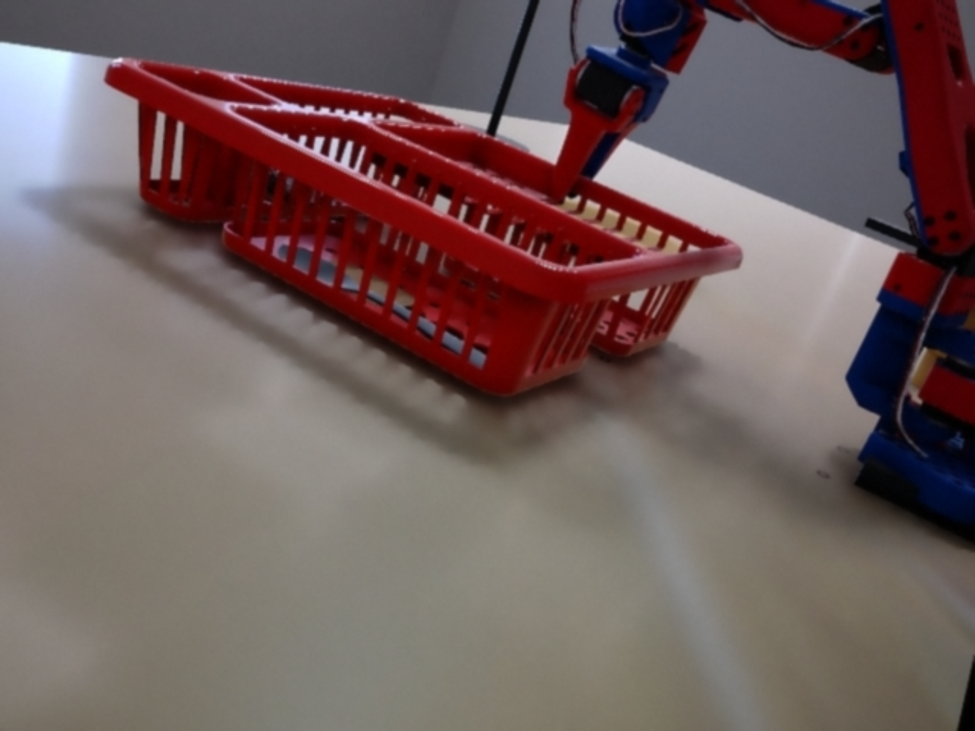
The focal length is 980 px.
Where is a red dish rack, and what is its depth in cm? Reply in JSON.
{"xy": [518, 344], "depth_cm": 42.3}
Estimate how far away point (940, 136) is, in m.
0.474
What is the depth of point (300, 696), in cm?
23.1
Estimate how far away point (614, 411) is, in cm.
47.5
